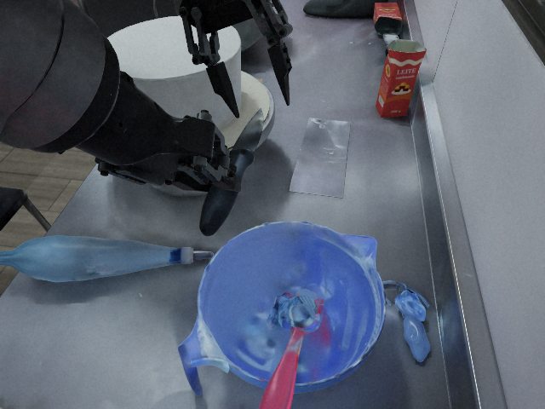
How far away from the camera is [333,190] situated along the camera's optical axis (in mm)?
657

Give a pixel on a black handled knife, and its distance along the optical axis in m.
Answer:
[217,198], 0.348 m

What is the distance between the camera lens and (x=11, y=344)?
0.481 metres

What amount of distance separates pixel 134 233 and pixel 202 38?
33.2cm

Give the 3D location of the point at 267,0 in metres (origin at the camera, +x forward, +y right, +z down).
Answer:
(0.350, -0.004, -0.182)

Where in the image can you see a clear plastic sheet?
(323, 176)

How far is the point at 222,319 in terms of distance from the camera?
1.510ft

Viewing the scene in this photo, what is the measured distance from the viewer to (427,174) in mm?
627

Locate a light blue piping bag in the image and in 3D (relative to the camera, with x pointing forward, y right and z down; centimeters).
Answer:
(58,257), at (50.1, -27.3, 6.8)

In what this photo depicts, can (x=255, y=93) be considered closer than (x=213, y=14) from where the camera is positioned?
No

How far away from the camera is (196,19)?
1.229 ft

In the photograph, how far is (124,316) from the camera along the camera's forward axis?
19.88 inches

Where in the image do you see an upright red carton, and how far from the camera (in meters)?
(401, 91), 0.761 meters

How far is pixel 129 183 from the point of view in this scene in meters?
0.679

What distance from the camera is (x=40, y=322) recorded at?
50.1 centimetres

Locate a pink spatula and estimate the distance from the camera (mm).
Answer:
(295, 312), 438 mm

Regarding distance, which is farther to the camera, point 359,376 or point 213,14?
point 359,376

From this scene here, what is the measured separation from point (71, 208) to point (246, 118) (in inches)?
12.67

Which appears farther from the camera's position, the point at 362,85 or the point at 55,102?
the point at 362,85

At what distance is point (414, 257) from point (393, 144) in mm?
264

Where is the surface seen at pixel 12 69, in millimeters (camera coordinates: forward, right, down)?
(145, -96, -50)

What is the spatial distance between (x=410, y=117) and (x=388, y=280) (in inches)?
16.32
